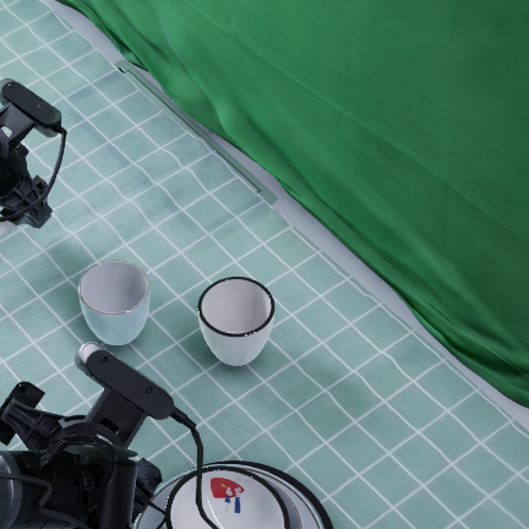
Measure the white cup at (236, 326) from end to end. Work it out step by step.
Actual span ~ 9.0 cm
Endpoints: (236, 276), (236, 366)
Span in pixels = 366 - 276 = 90 px
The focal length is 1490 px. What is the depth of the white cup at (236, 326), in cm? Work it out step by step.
Depth = focal length * actual span / span in pixels = 1490 * 9.0 / 90 = 149.0 cm
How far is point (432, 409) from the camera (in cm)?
147.3
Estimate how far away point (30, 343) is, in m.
1.557
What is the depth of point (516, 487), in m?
1.409
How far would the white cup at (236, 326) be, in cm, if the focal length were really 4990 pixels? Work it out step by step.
Depth = focal length * actual span / span in pixels = 4990 * 9.0 / 90 = 499.0 cm
